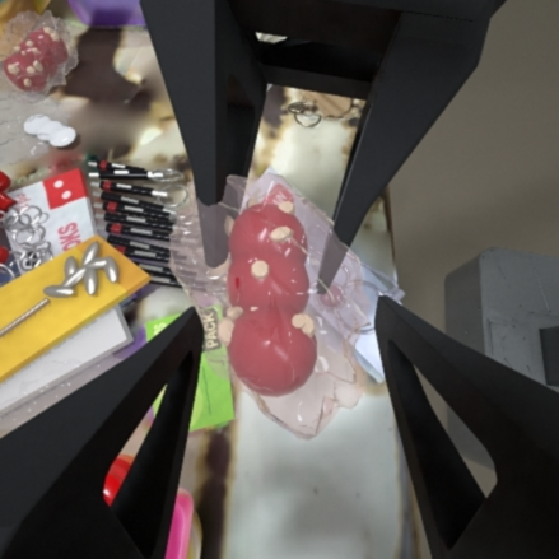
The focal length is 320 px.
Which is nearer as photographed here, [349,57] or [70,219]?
[349,57]

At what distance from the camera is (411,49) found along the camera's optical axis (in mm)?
65

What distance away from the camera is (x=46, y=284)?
219 mm

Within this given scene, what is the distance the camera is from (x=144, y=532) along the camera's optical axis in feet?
0.283

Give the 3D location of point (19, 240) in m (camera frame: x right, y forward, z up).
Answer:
(-0.197, 0.242, 0.033)

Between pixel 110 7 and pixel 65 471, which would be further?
pixel 110 7

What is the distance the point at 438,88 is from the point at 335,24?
0.031m

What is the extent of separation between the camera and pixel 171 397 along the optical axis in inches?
4.00

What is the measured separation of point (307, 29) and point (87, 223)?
9.05 inches

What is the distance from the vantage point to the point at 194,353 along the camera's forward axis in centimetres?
10.8

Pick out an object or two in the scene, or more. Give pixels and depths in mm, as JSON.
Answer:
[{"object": "clear plastic bag", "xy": [255, 282], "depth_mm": 89}, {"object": "white card", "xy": [112, 325], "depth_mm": 221}]

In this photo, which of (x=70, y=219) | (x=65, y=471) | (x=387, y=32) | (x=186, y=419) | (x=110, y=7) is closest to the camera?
(x=65, y=471)

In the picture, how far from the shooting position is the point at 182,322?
0.325 ft

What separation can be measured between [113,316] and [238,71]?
0.612 feet

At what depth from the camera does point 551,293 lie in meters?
0.773

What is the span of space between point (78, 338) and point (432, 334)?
220 mm

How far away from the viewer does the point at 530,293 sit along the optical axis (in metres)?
0.774

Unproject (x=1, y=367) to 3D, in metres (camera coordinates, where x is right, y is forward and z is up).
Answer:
(-0.170, 0.206, -0.051)
